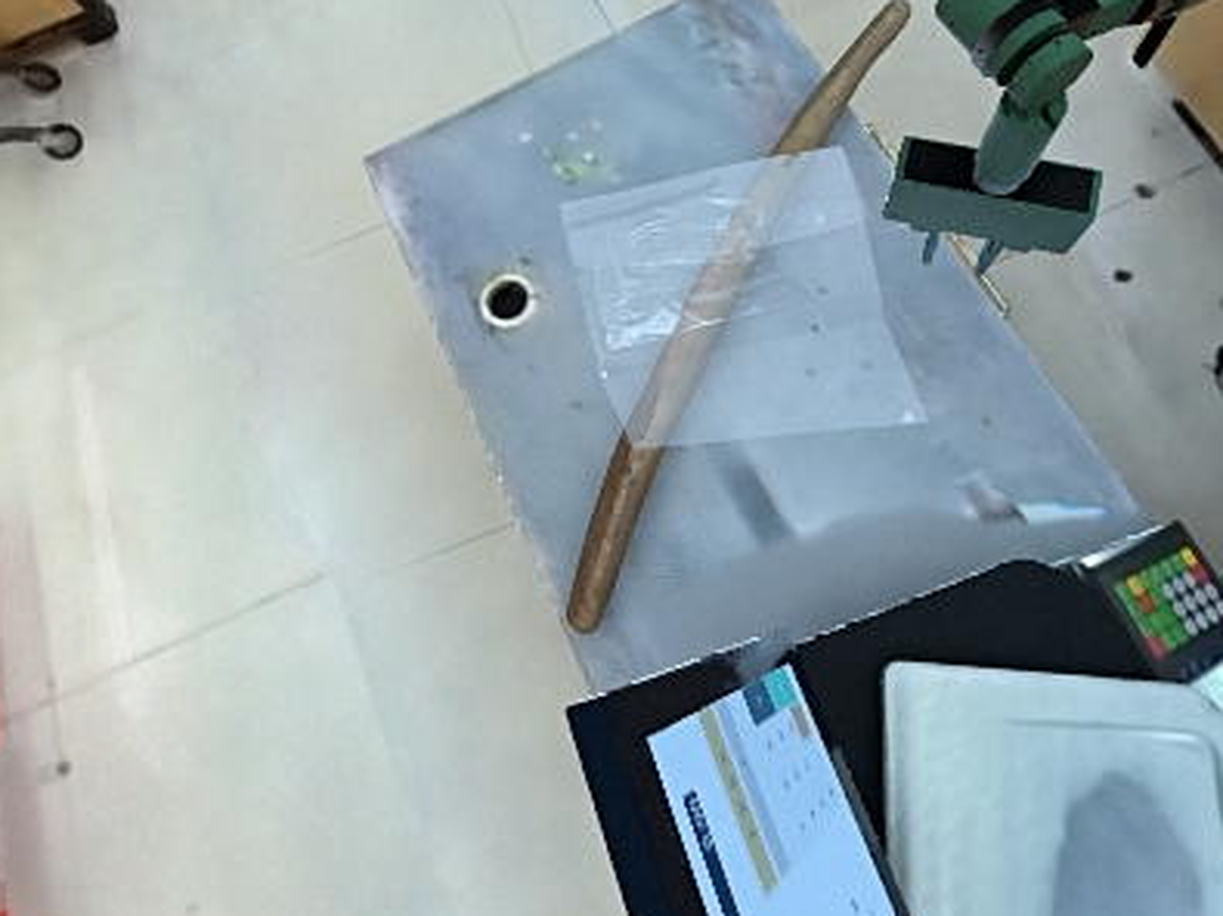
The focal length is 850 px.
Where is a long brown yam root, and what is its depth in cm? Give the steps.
Pixel: (642, 471)
Opposite edges: (573, 631), (640, 448)
Apparent size = sqrt((640 - 573)^2 + (631 - 448)^2) = 195 px
Actual size: about 20.1 cm
Depth = focal length * actual size / apparent size = 850 * 20.1 / 195 = 87.6 cm
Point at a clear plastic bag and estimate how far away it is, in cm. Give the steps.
Pixel: (766, 295)
Opposite edges: (591, 347), (878, 282)
Apparent size = sqrt((878 - 591)^2 + (347 - 282)^2) = 294 px
Actual size: about 33.9 cm
Depth = focal length * actual size / apparent size = 850 * 33.9 / 294 = 98.0 cm
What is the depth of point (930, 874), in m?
0.68
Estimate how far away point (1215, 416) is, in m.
1.66
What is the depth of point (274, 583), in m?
1.80
